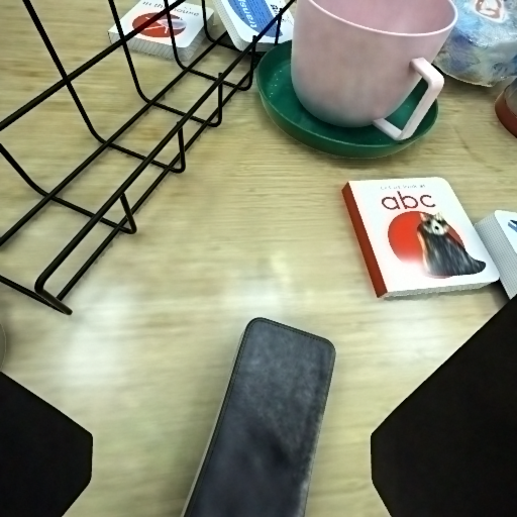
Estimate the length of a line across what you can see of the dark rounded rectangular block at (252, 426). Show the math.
Physical size ~ 4.8 cm
Edges: (216, 415), (316, 448)
Size in the image = sqrt((316 - 216)**2 + (448 - 415)**2) = 105 px
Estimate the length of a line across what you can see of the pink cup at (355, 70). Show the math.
Physical size ~ 11.7 cm
Edges: (290, 70), (437, 70)
Size in the image = 437 - 290 = 147 px
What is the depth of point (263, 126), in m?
0.279
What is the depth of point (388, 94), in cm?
23.6
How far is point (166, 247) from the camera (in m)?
0.207
